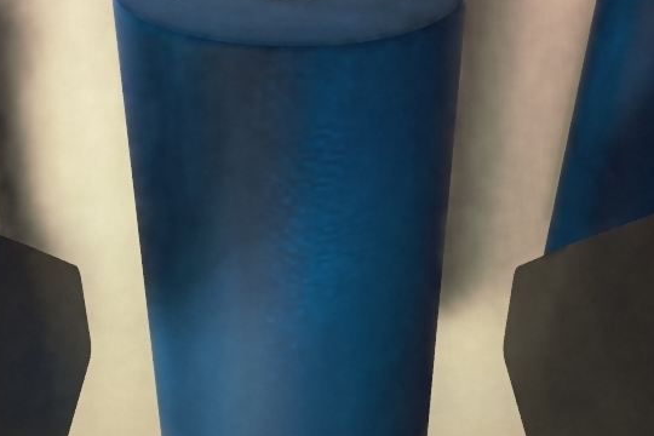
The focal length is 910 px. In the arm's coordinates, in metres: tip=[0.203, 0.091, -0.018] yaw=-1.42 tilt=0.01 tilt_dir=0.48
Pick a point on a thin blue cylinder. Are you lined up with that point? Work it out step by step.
Thin blue cylinder: pixel (653, 26)
Where the gripper would land: (297, 193)
Error right in the image ≈ 0.034 m
Error up in the image ≈ 0.027 m
Image right, in the arm's axes = (cos(yaw), sin(yaw)) = (cos(-1.42), sin(-1.42)) = (0.150, -0.989)
Image up, in the arm's axes = (-sin(yaw), cos(yaw)) = (0.989, 0.150)
Move = error right × image right + error up × image up = 0.034 × (0.150, -0.989) + 0.027 × (0.989, 0.150) = (0.032, -0.030) m
Target = tip + move = (0.203, 0.091) + (0.032, -0.030) = (0.235, 0.061) m
Length of the move = √(0.032² + (-0.030)²) = 0.044 m
Lined up (within 0.02 m)? 0.044 ≥ 0.02, so no
